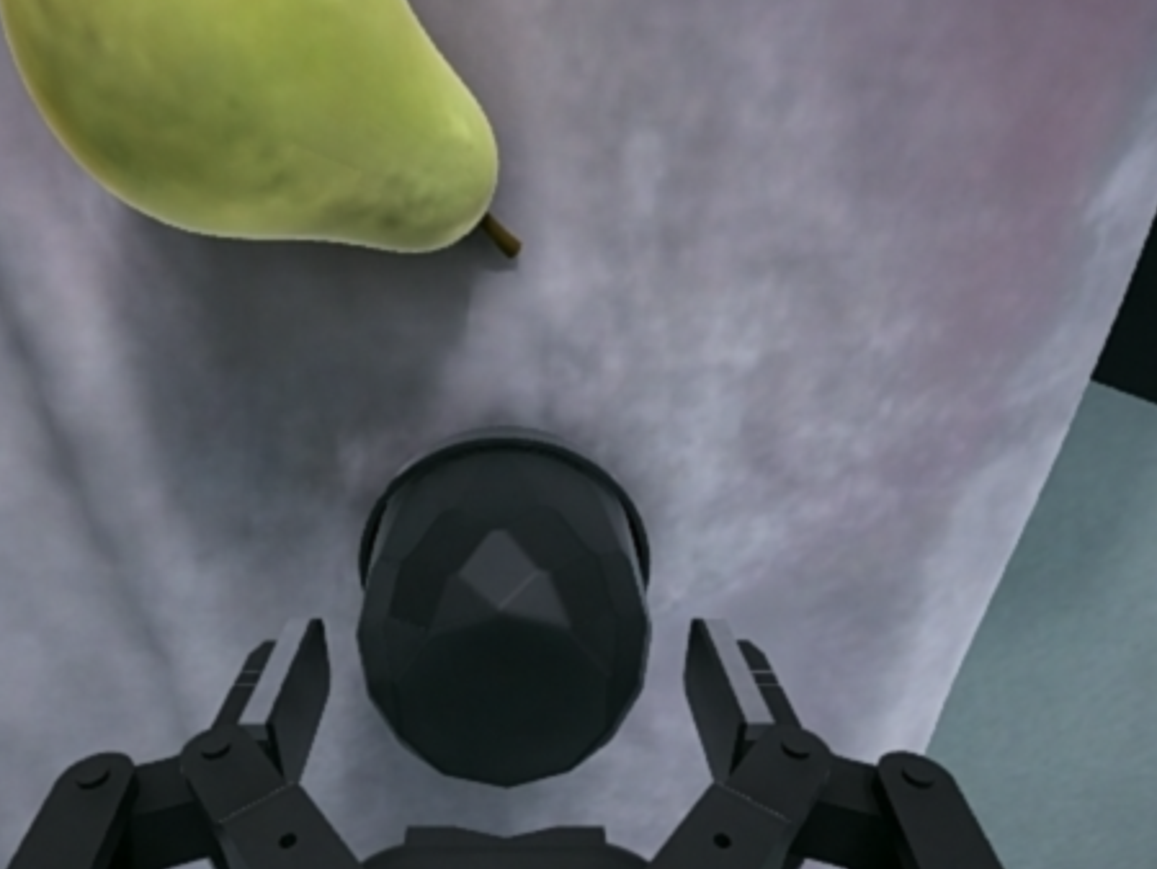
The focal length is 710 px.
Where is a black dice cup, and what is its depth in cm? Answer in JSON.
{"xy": [545, 555], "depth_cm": 15.1}
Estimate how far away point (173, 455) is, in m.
0.203
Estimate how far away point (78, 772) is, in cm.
11.7
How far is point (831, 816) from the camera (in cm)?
12.1
